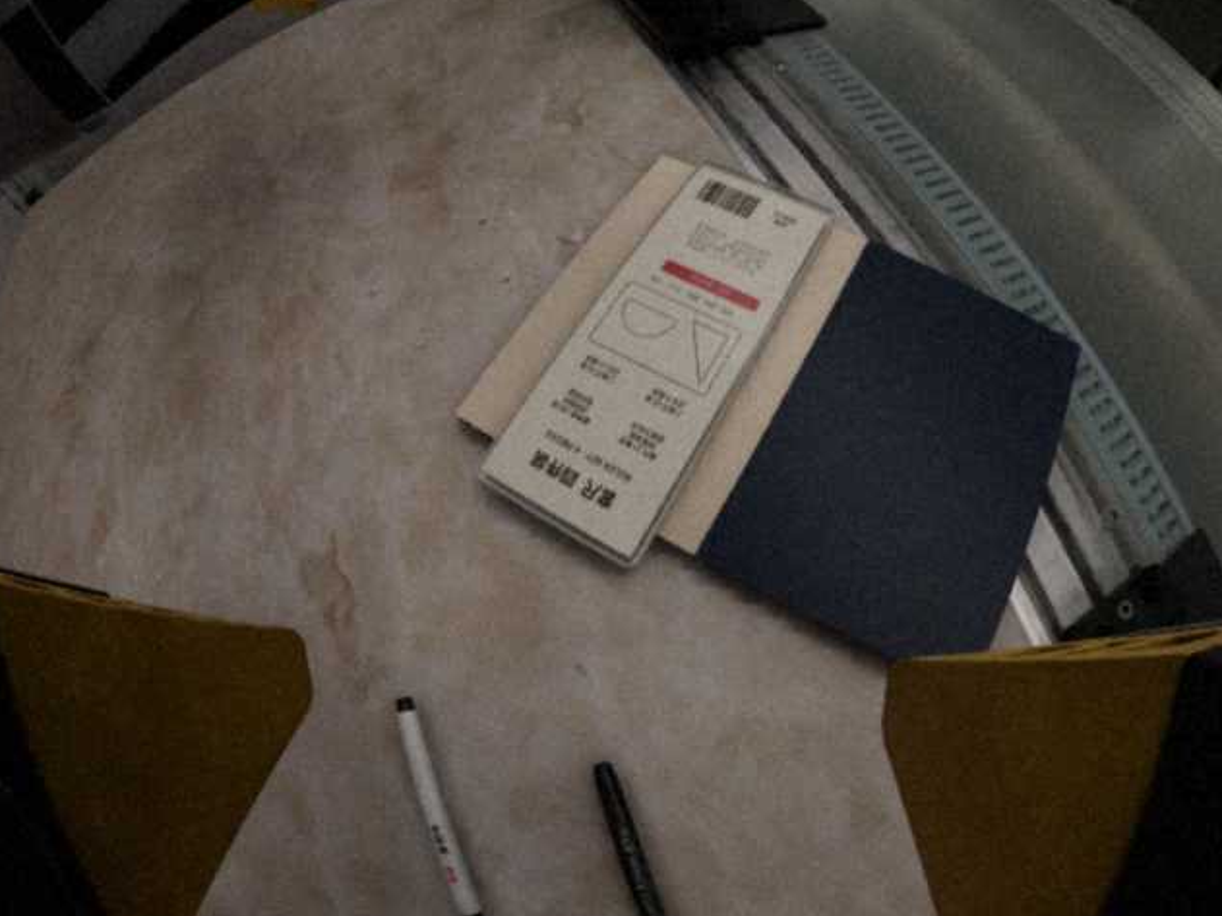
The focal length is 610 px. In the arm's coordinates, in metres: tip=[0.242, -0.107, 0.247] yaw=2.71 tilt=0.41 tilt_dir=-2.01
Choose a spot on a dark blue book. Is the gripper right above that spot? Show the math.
Dark blue book: pixel (926, 382)
Spot straight below the gripper: (647, 676)
Offset right in the image ≈ 0.124 m
Offset up in the image ≈ 0.123 m
Image right, in the arm's axes = (cos(yaw), sin(yaw)) = (cos(2.71), sin(2.71)) = (-0.908, 0.418)
Image up, in the arm's axes = (-sin(yaw), cos(yaw)) = (-0.418, -0.908)
Move = offset right × image right + offset up × image up = 0.124 × (-0.908, 0.418) + 0.123 × (-0.418, -0.908) = (-0.164, -0.060) m
Target = tip + move = (0.242, -0.107) + (-0.164, -0.060) = (0.078, -0.167) m
Length of the move = √((-0.164)² + (-0.060)²) = 0.175 m
Lined up (within 0.02 m)? 0.175 ≥ 0.02, so no
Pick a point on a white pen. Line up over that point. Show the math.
White pen: pixel (467, 913)
Spot straight below the gripper: (647, 676)
Offset right in the image ≈ -0.072 m
Offset up in the image ≈ -0.108 m
Image right, in the arm's axes = (cos(yaw), sin(yaw)) = (cos(2.71), sin(2.71)) = (-0.908, 0.418)
Image up, in the arm's axes = (-sin(yaw), cos(yaw)) = (-0.418, -0.908)
Move = offset right × image right + offset up × image up = -0.072 × (-0.908, 0.418) + (-0.108) × (-0.418, -0.908) = (0.111, 0.068) m
Target = tip + move = (0.242, -0.107) + (0.111, 0.068) = (0.353, -0.039) m
Length of the move = √(0.111² + 0.068²) = 0.130 m
Lined up already (within 0.02 m)? 0.130 ≥ 0.02, so no
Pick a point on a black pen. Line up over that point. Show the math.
Black pen: pixel (616, 816)
Spot straight below the gripper: (647, 676)
Offset right in the image ≈ -0.010 m
Offset up in the image ≈ -0.056 m
Image right, in the arm's axes = (cos(yaw), sin(yaw)) = (cos(2.71), sin(2.71)) = (-0.908, 0.418)
Image up, in the arm's axes = (-sin(yaw), cos(yaw)) = (-0.418, -0.908)
Move = offset right × image right + offset up × image up = -0.010 × (-0.908, 0.418) + (-0.056) × (-0.418, -0.908) = (0.032, 0.047) m
Target = tip + move = (0.242, -0.107) + (0.032, 0.047) = (0.274, -0.060) m
Length of the move = √(0.032² + 0.047²) = 0.057 m
Lined up already (within 0.02 m)? 0.057 ≥ 0.02, so no
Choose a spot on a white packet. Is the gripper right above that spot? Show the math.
White packet: pixel (605, 483)
Spot straight below the gripper: (647, 676)
Offset right in the image ≈ -0.016 m
Offset up in the image ≈ 0.076 m
Image right, in the arm's axes = (cos(yaw), sin(yaw)) = (cos(2.71), sin(2.71)) = (-0.908, 0.418)
Image up, in the arm's axes = (-sin(yaw), cos(yaw)) = (-0.418, -0.908)
Move = offset right × image right + offset up × image up = -0.016 × (-0.908, 0.418) + 0.076 × (-0.418, -0.908) = (-0.017, -0.076) m
Target = tip + move = (0.242, -0.107) + (-0.017, -0.076) = (0.225, -0.183) m
Length of the move = √((-0.017)² + (-0.076)²) = 0.078 m
Lined up (within 0.02 m)? 0.078 ≥ 0.02, so no
